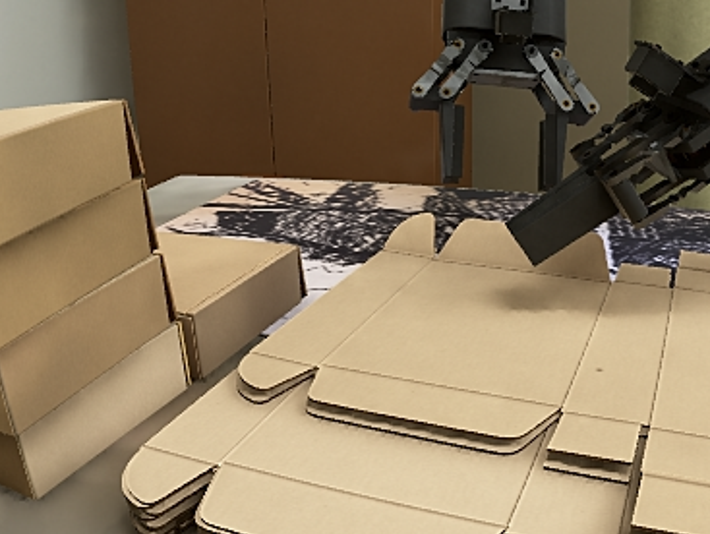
Given 0.5m, is the brown box seen at column 80, row 341 nearer the camera than that? Return a boolean.
=> True
Between the brown flat cardboard blank seen at column 443, row 322 and point column 287, row 529, which is further from where the shot was taken?
=> brown flat cardboard blank seen at column 443, row 322
Camera distance of point column 246, row 283, in m? Digits only.
=> 0.463
What's the distance to point column 680, row 504 from the camera position, in m? Digits only.
=> 0.248
Can you tell how far point column 542, row 12 is from the camera, in m? Digits only.
=> 0.539
